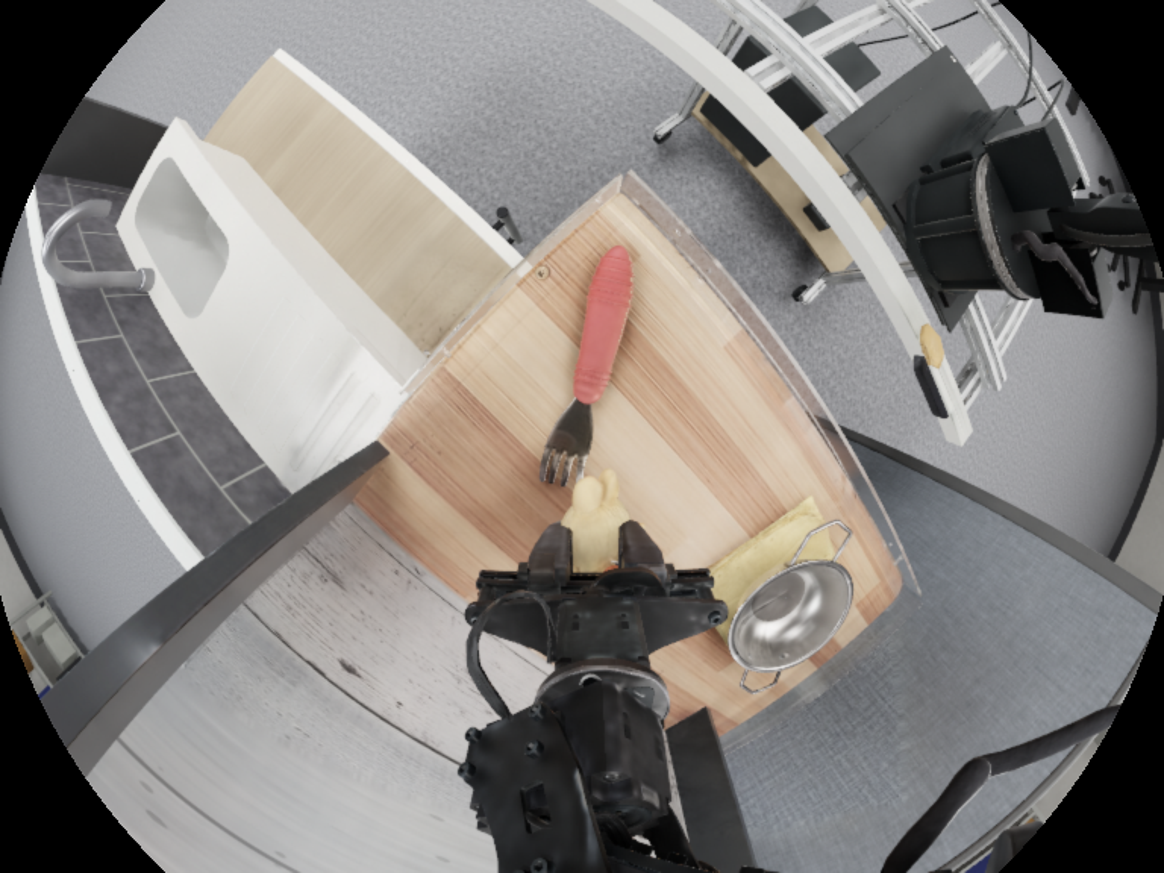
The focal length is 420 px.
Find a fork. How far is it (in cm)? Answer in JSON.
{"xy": [570, 434], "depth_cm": 23.4}
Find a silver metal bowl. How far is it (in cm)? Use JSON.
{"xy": [775, 628], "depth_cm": 27.1}
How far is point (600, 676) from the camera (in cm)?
9.9
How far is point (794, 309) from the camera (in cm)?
79.9
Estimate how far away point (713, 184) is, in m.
0.729
